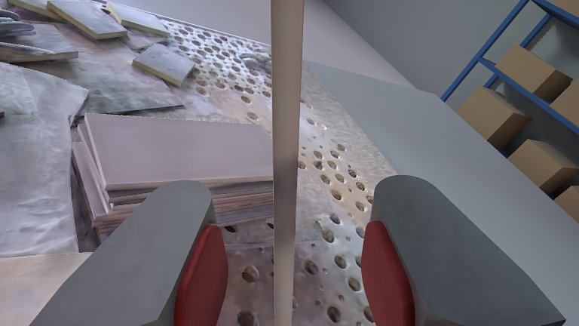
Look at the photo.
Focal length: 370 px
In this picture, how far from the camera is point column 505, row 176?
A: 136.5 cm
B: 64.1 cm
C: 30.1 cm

A

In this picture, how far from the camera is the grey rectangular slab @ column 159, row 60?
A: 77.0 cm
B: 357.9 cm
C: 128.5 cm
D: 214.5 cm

A

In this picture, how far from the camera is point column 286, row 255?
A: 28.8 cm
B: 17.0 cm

B

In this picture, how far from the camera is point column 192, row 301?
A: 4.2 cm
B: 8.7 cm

B

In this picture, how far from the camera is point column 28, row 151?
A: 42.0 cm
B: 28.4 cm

A

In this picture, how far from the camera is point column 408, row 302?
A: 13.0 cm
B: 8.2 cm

B

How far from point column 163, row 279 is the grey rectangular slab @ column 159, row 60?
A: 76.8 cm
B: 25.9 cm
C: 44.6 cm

A

